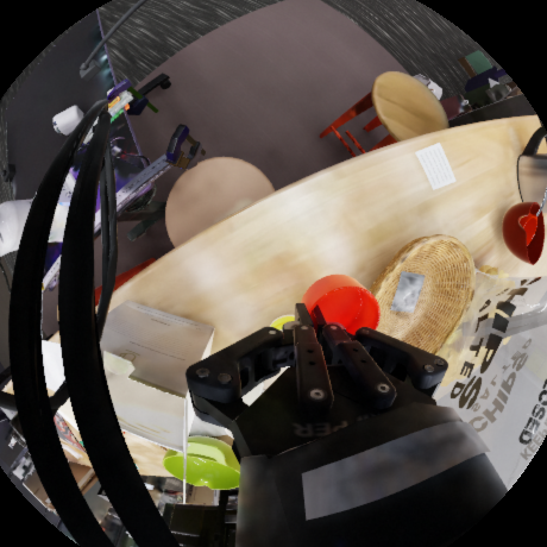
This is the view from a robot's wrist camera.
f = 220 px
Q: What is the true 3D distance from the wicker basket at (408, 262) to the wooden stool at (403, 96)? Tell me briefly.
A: Looks like 67.4 centimeters.
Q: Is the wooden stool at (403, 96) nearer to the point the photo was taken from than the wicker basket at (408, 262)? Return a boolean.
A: False
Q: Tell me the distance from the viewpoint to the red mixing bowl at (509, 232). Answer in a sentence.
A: Its depth is about 25.2 centimeters.
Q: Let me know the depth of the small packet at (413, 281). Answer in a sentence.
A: It's about 27.3 centimeters away.
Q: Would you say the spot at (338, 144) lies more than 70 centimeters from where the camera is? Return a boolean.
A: True
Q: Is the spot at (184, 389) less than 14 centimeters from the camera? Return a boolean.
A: False
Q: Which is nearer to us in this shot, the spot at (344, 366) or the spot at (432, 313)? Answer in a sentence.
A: The spot at (344, 366) is nearer.
